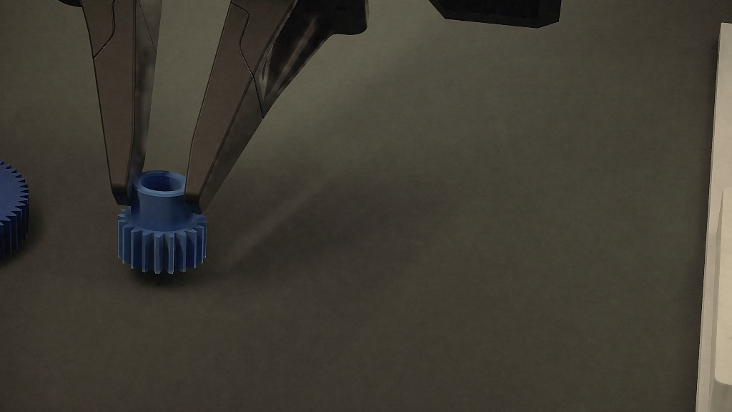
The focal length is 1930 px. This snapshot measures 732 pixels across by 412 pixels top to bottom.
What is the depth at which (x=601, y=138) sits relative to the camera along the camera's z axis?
0.591 meters

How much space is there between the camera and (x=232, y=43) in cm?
48.2

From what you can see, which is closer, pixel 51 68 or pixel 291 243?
pixel 291 243

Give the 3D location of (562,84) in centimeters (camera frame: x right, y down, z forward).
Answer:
(6.4, -3.9, 62.8)

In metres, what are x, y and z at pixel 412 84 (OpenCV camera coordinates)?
(0.015, -0.039, 0.620)

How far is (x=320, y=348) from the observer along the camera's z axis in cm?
46.6

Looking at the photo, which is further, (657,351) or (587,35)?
(587,35)

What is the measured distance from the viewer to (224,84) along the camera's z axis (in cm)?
48.0

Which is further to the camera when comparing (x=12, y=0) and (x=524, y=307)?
(x=12, y=0)

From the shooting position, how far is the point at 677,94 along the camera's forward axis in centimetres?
62.7

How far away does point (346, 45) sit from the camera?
64.8 cm

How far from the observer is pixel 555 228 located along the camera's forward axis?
20.97 inches

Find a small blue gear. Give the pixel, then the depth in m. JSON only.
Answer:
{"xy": [146, 232], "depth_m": 0.482}

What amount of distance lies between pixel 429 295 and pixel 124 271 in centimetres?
7.9

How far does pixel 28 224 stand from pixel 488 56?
0.197 m

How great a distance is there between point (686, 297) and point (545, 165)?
0.274ft

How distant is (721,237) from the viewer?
19.26 inches

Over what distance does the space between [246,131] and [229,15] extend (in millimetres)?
31
